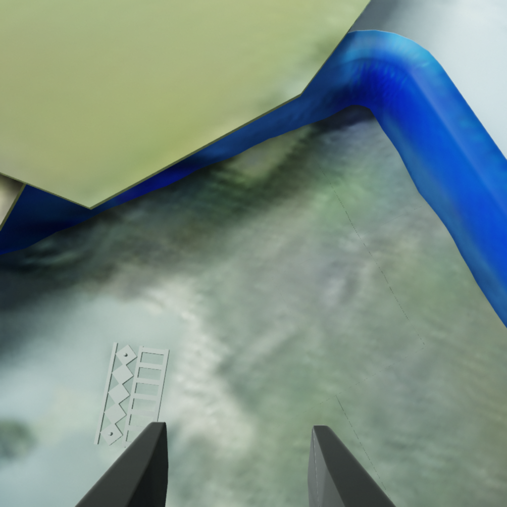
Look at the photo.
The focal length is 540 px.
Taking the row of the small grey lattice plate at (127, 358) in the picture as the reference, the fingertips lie below it.
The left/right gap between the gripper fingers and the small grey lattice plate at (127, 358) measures 33 mm to the left.
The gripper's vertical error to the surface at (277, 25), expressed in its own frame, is 72 mm up.
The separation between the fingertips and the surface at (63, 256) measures 89 mm.
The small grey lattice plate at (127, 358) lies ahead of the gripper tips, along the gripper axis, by 49 mm.
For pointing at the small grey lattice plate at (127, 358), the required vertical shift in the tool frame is down.
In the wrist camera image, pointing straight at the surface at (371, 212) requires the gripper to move up.
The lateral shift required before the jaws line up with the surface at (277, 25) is 10 mm to the right.
